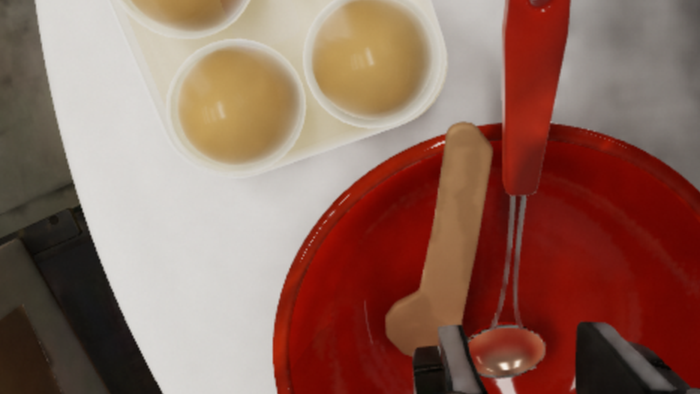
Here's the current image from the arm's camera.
What translation of the gripper, in its own frame, lands the fingertips on the surface at x=203, y=199?
Answer:
106mm to the left; 18mm up; 110mm forward
Say whether the wooden spoon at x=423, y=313 is less than 75mm from the pincer tips.
Answer:
No
